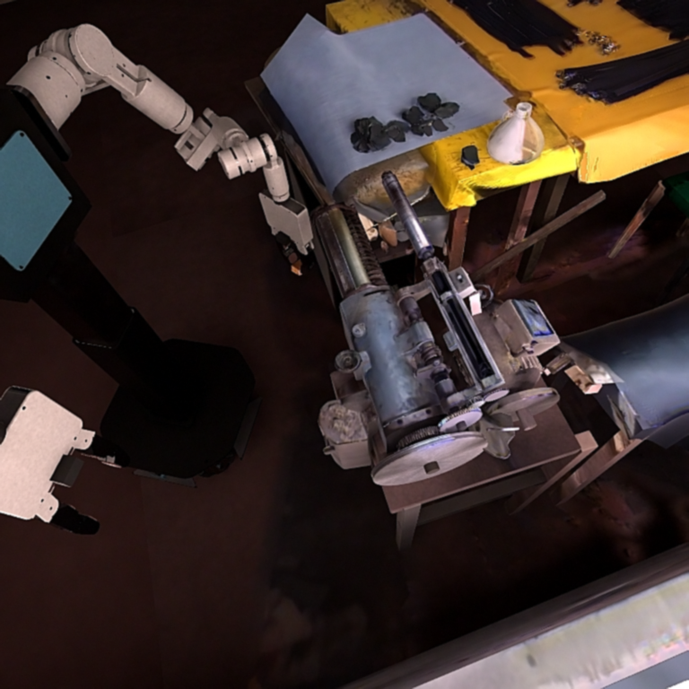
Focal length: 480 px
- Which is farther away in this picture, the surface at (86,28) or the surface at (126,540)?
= surface at (126,540)
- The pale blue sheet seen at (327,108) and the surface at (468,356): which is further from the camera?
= pale blue sheet seen at (327,108)
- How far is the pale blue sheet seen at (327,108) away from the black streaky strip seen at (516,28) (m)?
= 0.81
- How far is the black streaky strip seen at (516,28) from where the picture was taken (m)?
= 1.80
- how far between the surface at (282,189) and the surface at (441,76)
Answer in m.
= 0.86
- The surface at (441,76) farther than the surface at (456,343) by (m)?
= 0.78
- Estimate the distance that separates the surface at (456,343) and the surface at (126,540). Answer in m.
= 1.53
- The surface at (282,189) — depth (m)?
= 1.25
